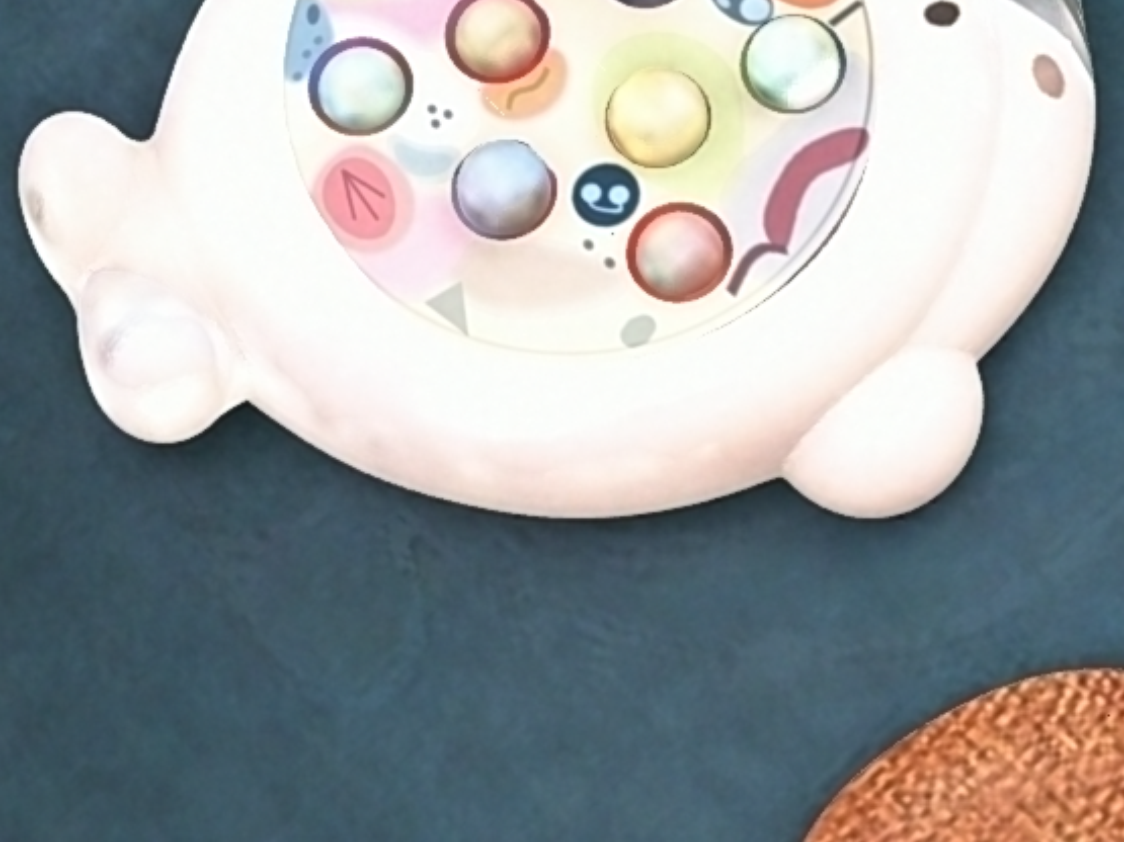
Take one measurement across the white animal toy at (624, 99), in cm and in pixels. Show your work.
Real span ~ 22.0 cm
Edges: (196, 14), (1085, 191)
Apparent span = sqrt((1085 - 196)**2 + (191 - 14)**2) = 906 px
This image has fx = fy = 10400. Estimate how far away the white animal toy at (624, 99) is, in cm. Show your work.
Distance = focal length * real span / apparent span = 10400 * 22.0 / 906 = 252.5 cm
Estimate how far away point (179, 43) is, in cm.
257.3
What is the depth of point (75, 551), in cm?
252.8
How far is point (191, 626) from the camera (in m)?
2.52
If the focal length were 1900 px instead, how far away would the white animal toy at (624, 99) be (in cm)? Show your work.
Distance = focal length * real span / apparent span = 1900 * 22.0 / 906 = 46.1 cm
